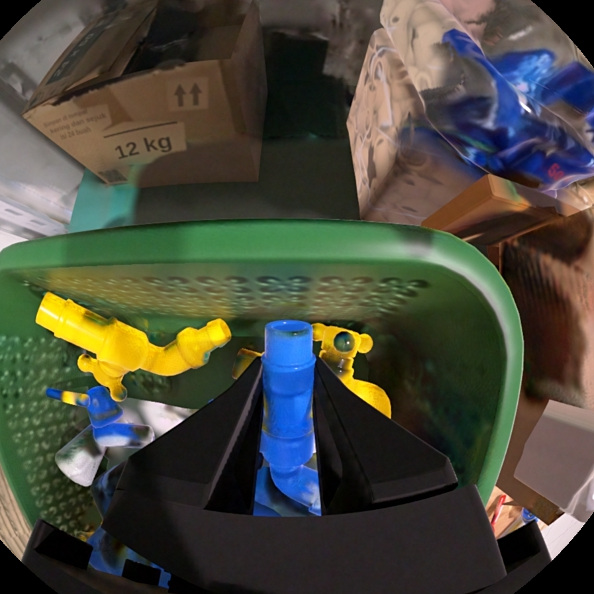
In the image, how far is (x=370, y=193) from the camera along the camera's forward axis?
27.6cm

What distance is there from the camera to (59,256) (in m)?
0.071

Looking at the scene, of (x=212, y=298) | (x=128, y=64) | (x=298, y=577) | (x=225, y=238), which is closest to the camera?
(x=298, y=577)

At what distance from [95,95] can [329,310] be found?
0.273 meters

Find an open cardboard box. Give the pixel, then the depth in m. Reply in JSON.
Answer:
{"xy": [200, 85], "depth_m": 0.156}

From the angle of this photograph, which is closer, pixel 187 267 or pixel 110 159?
pixel 187 267

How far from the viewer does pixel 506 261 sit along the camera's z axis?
0.168m

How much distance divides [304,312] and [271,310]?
0.018 m

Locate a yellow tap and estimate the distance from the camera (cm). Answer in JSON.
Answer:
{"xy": [111, 352], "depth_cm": 11.4}

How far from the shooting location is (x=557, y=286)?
111mm

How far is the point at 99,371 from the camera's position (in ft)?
0.409

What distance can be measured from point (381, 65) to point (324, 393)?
0.287m

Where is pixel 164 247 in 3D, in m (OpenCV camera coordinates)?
(-0.041, -0.015, 0.073)

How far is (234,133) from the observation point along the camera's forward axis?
229mm

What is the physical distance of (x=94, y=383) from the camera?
0.150 meters

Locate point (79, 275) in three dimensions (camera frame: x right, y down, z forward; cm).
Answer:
(-8.9, -0.8, 8.1)

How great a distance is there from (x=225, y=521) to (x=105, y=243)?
3.46 inches

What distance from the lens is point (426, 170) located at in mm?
181

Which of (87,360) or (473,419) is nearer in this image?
(473,419)
